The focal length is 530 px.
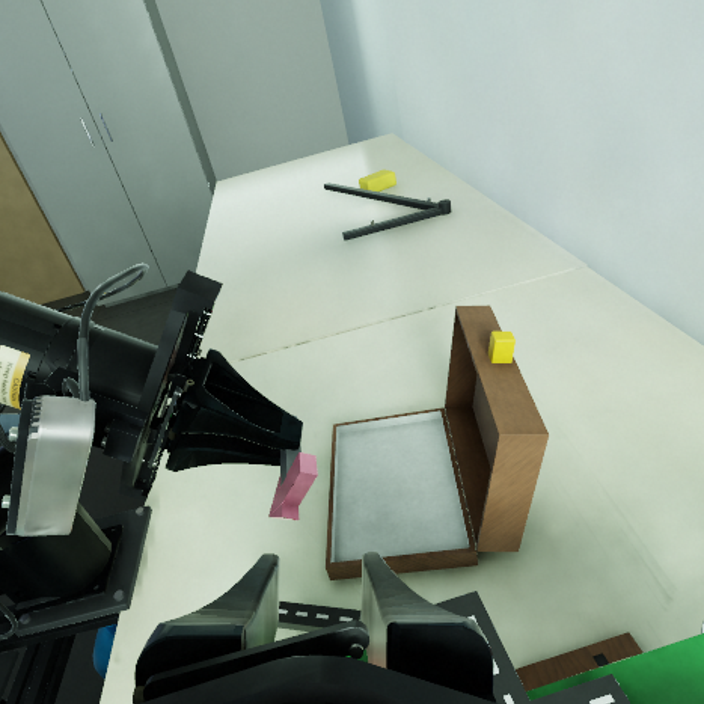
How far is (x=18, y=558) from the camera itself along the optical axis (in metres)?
0.45

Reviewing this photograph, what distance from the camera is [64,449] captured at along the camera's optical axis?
207 mm

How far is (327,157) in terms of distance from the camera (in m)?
1.95

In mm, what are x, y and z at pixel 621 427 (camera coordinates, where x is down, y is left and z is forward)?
(80, -288, 576)

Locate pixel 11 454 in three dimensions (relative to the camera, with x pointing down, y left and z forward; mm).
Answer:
(88, 295, 440)

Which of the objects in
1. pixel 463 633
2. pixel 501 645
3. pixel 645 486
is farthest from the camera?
pixel 645 486

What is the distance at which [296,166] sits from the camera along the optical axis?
1.94 m

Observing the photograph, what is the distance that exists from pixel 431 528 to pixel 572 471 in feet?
0.52

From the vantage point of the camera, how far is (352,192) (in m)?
1.47

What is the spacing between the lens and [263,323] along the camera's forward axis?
3.108 feet

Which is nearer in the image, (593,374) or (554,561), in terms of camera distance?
(554,561)

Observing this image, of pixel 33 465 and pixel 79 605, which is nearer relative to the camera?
pixel 33 465

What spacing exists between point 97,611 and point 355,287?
0.68 m

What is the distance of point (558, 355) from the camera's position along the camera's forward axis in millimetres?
702

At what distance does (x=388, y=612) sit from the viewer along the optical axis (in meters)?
0.14

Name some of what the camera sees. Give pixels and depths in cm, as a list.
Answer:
- case [427, 517]: 51.6 cm
- arrow [299, 480]: 27.6 cm
- black hinged bars [430, 210]: 119.8 cm

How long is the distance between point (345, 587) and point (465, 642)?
0.39 meters

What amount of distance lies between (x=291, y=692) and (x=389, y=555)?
0.41m
